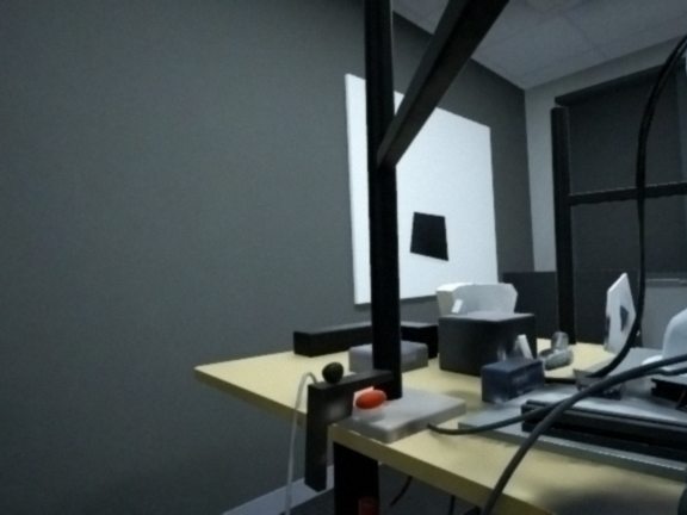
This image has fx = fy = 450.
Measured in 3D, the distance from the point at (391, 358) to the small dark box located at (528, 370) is 175 mm.
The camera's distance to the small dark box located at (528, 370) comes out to 534 mm.
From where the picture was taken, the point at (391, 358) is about 511 mm away.
